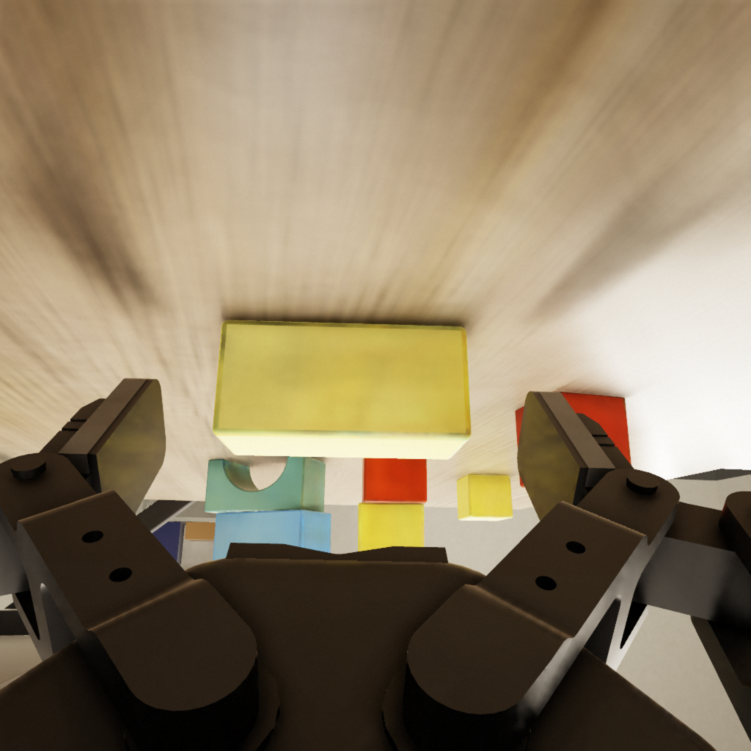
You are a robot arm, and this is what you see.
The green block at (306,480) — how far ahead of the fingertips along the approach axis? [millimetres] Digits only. 155
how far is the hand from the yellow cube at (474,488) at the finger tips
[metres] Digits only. 0.267
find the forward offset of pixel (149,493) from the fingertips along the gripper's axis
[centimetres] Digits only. 32.2
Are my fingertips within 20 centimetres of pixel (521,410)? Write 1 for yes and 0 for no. 1
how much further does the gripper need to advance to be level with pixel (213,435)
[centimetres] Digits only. 12.4
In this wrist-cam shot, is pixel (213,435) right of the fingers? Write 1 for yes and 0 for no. 0
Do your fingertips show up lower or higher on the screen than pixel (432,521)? higher
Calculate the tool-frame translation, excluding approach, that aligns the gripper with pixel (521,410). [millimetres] right by 64 / down by 36
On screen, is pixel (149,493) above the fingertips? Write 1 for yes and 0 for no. 0
